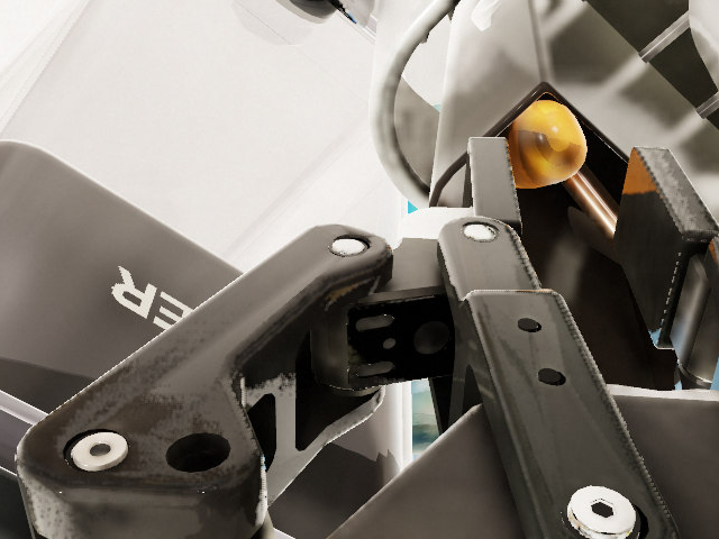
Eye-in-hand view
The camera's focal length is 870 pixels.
* **range to the surface at (418, 526):** 7.9 centimetres
* **range to the surface at (163, 339):** 9.9 centimetres
* **range to the surface at (676, 151):** 22.4 centimetres
* **range to the surface at (427, 273):** 12.3 centimetres
* **range to the surface at (452, 335):** 12.4 centimetres
* **range to the surface at (180, 359):** 9.6 centimetres
* **the surface at (501, 241) camera range:** 12.2 centimetres
* **d(the surface at (427, 273), the surface at (501, 241)):** 1.1 centimetres
